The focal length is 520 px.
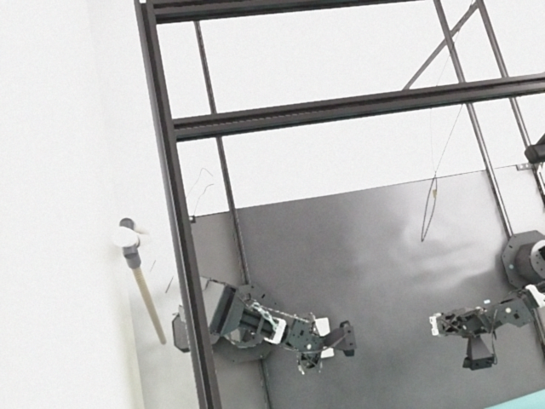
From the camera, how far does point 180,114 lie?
7.858 feet

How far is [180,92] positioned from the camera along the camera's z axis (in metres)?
2.42

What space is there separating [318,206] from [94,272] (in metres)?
0.68

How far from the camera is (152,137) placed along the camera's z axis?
2.35 meters

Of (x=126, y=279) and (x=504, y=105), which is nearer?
(x=126, y=279)

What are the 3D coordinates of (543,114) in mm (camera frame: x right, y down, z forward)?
(1400, -464, 2686)

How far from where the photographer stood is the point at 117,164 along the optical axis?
90.29 inches

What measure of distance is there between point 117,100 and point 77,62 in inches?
23.91

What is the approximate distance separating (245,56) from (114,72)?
619 millimetres

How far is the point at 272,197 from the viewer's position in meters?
2.36

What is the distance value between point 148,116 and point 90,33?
0.47 meters

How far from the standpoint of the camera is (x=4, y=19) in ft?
2.99

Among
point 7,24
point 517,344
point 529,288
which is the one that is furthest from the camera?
point 517,344

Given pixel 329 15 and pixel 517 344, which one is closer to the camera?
pixel 517 344

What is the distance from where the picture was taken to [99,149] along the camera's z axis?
197.8 cm

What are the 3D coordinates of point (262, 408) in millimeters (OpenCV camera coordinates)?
(-27, 562, 1434)

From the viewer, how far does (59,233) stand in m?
1.06

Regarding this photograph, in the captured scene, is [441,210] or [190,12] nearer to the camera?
[190,12]

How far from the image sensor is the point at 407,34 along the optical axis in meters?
2.69

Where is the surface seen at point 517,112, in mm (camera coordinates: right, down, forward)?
(834, -315, 1772)

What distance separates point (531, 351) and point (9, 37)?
160.3cm

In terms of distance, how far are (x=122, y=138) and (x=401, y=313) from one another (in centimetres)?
144.7

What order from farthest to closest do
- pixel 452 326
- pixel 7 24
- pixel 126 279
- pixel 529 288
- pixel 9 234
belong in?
pixel 126 279 → pixel 452 326 → pixel 529 288 → pixel 7 24 → pixel 9 234
